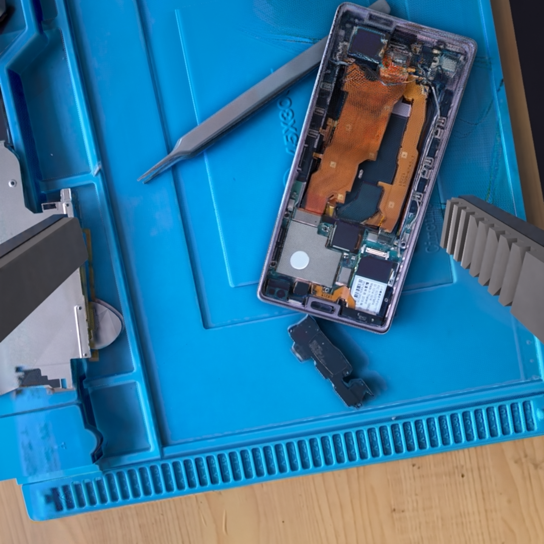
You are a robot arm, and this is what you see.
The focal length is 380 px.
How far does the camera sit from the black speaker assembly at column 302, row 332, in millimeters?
It's roughly 202 mm from the lens.
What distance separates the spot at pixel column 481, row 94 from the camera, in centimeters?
Somewhere near 19.9 cm.
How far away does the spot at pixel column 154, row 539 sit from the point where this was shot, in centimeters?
Somewhere near 22.1 cm.
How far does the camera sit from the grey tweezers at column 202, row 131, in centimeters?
About 19.5 cm from the camera.
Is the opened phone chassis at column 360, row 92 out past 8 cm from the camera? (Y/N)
Y
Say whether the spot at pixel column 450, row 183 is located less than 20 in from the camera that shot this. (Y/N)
Y
